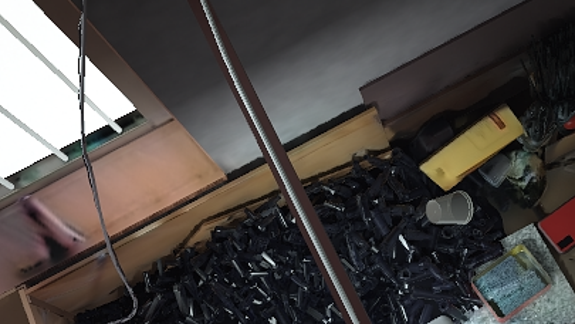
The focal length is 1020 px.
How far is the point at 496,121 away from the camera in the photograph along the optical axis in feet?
6.32

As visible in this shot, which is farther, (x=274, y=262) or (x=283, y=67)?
(x=274, y=262)

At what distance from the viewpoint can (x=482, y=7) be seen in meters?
1.73

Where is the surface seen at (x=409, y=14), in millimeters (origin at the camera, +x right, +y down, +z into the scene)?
(199, -239, 1643)

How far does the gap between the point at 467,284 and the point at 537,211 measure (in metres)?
0.22

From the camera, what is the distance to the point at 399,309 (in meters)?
1.93

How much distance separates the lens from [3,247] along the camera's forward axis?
6.255 feet

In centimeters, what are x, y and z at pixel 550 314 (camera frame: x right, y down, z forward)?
(49.7, 28.9, 191.4)

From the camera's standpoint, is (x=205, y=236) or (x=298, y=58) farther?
(x=205, y=236)

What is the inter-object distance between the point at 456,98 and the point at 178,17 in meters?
0.77

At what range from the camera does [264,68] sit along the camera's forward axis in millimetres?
1591

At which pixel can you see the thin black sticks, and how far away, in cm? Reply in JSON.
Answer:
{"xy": [574, 71], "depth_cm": 186.1}

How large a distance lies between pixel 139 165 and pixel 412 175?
20.92 inches

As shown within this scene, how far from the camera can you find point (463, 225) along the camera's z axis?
6.411 ft

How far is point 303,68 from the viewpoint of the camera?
1.65 metres

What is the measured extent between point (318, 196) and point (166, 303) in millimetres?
357

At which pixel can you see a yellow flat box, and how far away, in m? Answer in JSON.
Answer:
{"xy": [464, 149], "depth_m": 1.948}

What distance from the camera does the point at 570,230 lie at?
1.97 metres
